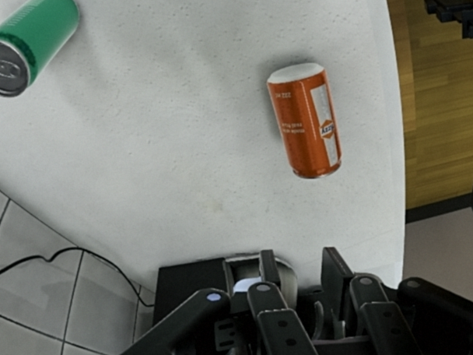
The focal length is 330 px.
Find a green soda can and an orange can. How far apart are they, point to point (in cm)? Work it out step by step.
Green soda can: pixel (29, 31), depth: about 18.9 cm
Orange can: pixel (316, 119), depth: about 28.7 cm
Gap across the image: about 23.1 cm
Depth gap = 28.7 - 18.9 = 9.8 cm
Total distance = sqrt(gap across the image^2 + depth gap^2) = sqrt(23.1^2 + 9.8^2) = 25.1 cm
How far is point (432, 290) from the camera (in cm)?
10.7
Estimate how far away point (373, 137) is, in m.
0.39
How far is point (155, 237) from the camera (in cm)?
59.5
